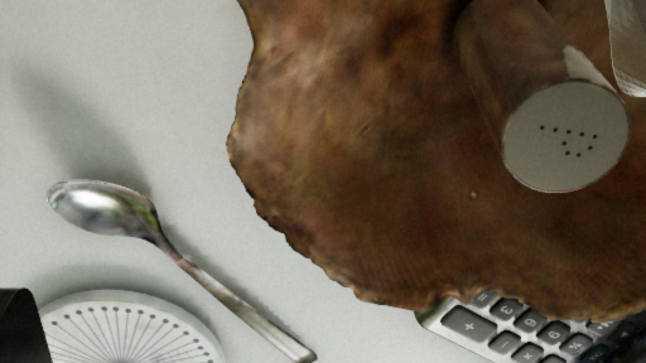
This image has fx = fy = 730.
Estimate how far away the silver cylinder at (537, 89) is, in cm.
19.5
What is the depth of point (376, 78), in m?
0.255
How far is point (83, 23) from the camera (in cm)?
26.7
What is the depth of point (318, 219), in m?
0.265
